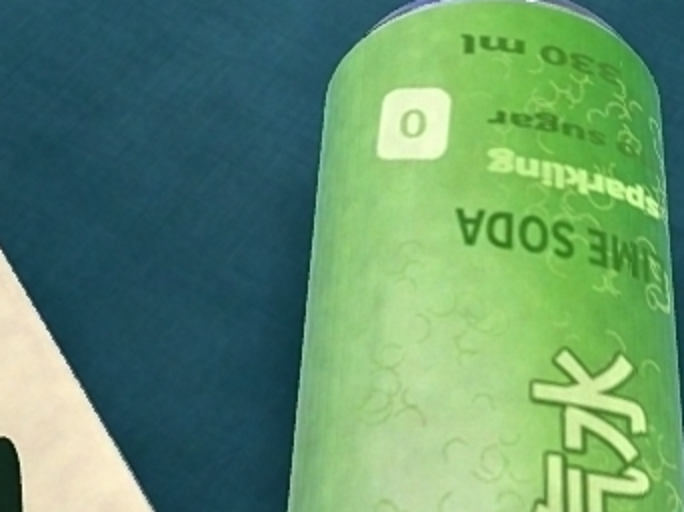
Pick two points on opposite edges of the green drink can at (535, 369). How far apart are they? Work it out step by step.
True span ≈ 5.3 cm
Edges: (300, 369), (677, 369)
Span in the image = 677 - 300 = 377 px
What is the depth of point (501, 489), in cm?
16.3
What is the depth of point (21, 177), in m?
0.255
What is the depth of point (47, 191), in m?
0.254
